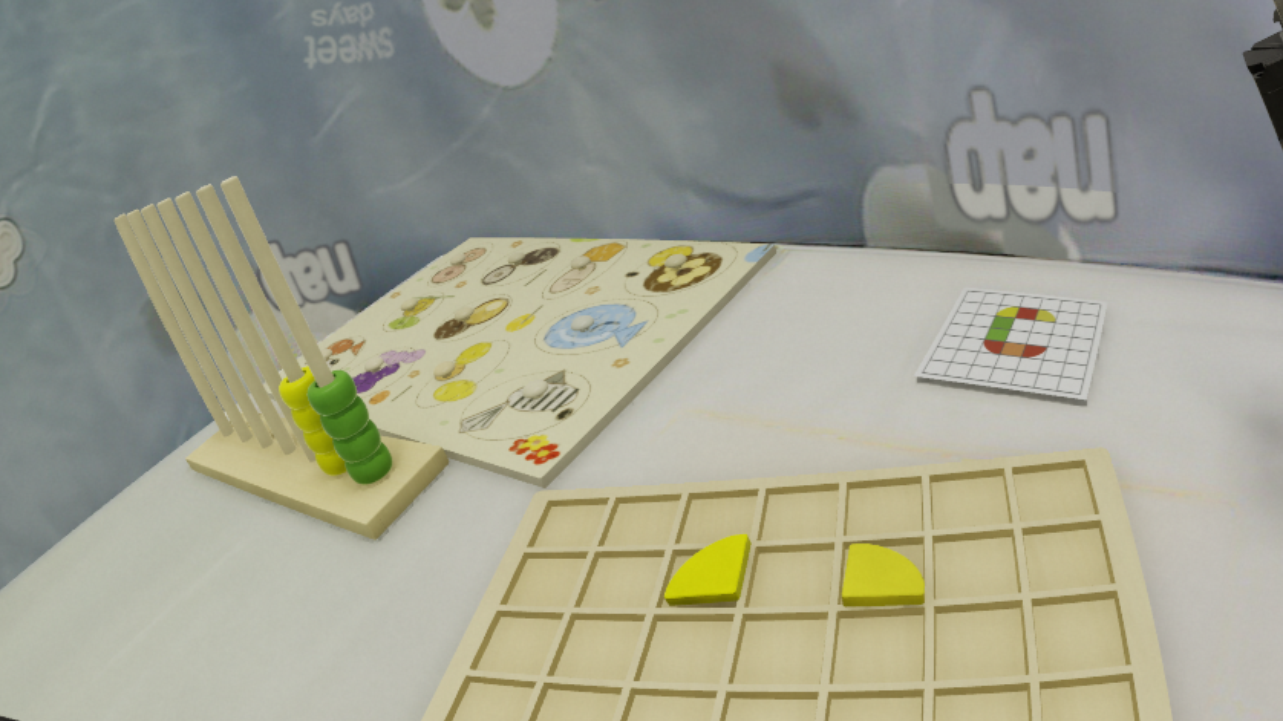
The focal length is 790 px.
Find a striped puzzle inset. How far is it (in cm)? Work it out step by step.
Position in the image: (556, 403)
Edge pixels: (461, 427), (589, 384)
Apparent span = √((589 − 461)² + (427 − 384)²) = 135 px
Actual span ≈ 6.7 cm
Depth = focal length × actual span ÷ apparent span = 790 × 6.7 ÷ 135 = 39.2 cm
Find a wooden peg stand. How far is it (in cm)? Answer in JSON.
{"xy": [284, 479], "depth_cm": 40.3}
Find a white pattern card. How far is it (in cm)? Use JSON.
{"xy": [1047, 329], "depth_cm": 29.4}
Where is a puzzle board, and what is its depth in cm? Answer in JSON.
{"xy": [631, 362], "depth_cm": 39.0}
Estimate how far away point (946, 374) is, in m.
0.298
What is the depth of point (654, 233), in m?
0.570
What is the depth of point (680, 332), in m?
0.398
